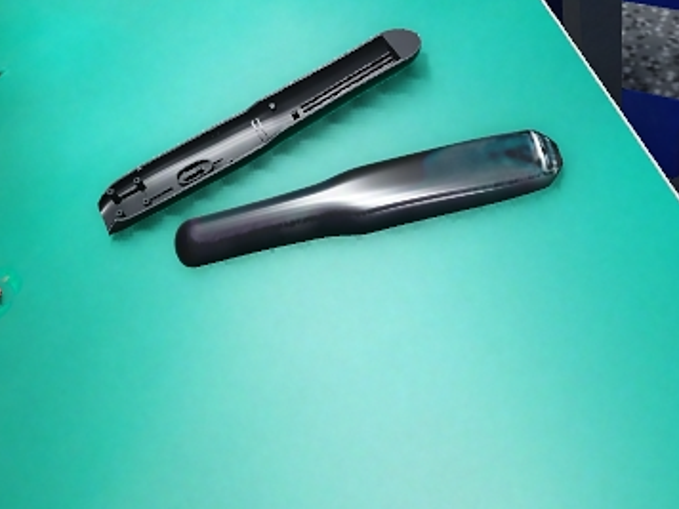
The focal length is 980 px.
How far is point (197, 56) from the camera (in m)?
0.70
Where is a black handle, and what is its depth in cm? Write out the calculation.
Pixel: (332, 210)
Edges: (173, 245), (559, 152)
Size in the image = √((559 - 173)² + (245 - 152)²) = 397 px
True size ≈ 23.1 cm
Depth = focal length × true size / size in the image = 980 × 23.1 / 397 = 57.0 cm
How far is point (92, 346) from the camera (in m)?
0.57
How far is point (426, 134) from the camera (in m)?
0.60
